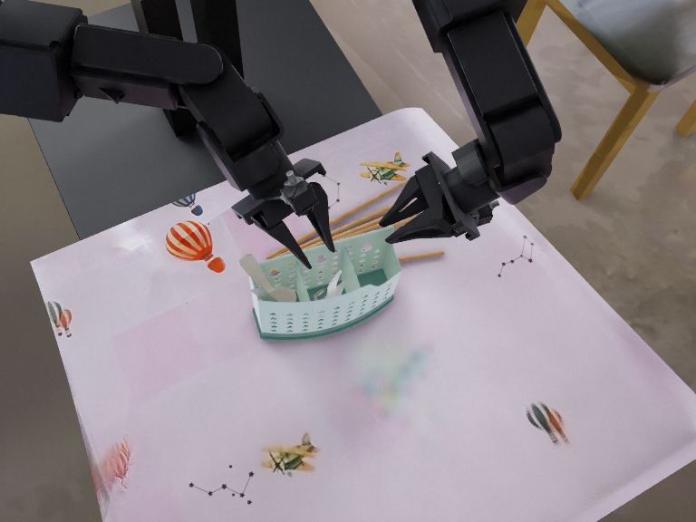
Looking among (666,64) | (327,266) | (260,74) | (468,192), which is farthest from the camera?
(260,74)

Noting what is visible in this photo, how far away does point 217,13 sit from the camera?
1.170m

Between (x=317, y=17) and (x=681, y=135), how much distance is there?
90.1cm

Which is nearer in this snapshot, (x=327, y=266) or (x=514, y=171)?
(x=514, y=171)

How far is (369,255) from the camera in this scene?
96.9cm

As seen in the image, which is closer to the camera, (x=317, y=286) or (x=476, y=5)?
(x=476, y=5)

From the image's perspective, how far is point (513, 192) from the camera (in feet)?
2.754

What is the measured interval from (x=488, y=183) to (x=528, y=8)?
2.643ft

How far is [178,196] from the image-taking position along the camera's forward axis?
52.82 inches

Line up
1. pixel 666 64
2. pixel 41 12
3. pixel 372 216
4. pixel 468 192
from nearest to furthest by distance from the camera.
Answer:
pixel 41 12 < pixel 468 192 < pixel 372 216 < pixel 666 64

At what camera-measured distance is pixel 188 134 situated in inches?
54.98

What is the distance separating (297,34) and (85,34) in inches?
31.89

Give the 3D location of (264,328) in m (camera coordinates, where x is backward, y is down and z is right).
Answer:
(-0.961, 0.087, -0.108)

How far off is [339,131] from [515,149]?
68.0 cm

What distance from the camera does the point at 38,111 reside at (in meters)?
0.757

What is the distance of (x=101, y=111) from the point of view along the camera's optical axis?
1407 mm

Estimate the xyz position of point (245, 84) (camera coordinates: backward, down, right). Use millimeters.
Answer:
(-767, -181, -106)

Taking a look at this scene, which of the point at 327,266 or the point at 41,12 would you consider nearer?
the point at 41,12

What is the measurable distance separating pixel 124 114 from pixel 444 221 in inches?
31.35

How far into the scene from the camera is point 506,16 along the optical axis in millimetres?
800

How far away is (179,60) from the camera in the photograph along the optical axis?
0.753 m

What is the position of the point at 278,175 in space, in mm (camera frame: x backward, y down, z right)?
(-788, -90, -73)

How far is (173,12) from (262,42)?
389 millimetres
